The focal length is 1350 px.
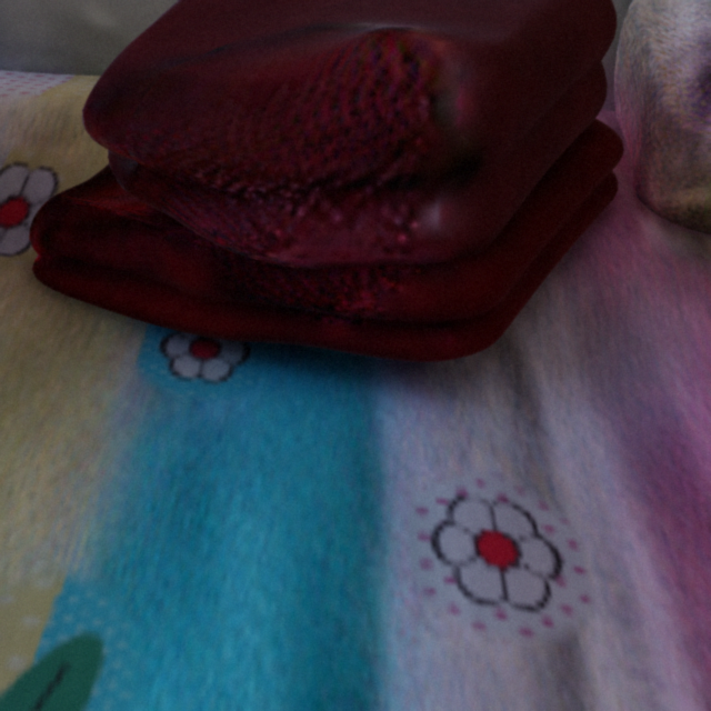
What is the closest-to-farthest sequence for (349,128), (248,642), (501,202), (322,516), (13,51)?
(248,642) < (322,516) < (349,128) < (501,202) < (13,51)

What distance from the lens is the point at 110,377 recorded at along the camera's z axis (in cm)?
55.5

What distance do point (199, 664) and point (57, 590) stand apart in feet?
0.185

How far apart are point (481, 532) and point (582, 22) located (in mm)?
269

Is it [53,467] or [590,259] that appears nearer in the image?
[53,467]

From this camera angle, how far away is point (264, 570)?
45.5 cm

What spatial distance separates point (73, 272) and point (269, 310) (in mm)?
106

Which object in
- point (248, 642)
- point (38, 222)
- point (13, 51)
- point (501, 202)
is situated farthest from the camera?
point (13, 51)

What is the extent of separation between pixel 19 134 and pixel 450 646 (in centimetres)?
44.6

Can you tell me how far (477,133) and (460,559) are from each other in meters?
0.166

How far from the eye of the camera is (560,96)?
620mm

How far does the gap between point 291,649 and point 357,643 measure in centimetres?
2.1

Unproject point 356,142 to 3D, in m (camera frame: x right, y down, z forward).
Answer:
(0.000, -0.082, 0.523)

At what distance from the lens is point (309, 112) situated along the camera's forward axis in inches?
20.53

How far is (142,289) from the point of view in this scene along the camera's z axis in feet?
1.949

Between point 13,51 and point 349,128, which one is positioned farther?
point 13,51

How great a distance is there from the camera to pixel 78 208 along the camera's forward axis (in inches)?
23.83

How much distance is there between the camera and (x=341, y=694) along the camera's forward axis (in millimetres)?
404

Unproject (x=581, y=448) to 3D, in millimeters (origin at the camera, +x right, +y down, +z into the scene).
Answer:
(93, 38, 559)

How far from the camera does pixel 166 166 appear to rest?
0.541m

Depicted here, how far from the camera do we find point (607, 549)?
0.495m

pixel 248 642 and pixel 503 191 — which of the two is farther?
pixel 503 191

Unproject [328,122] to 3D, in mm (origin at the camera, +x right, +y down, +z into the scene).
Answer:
(-10, -90, 521)
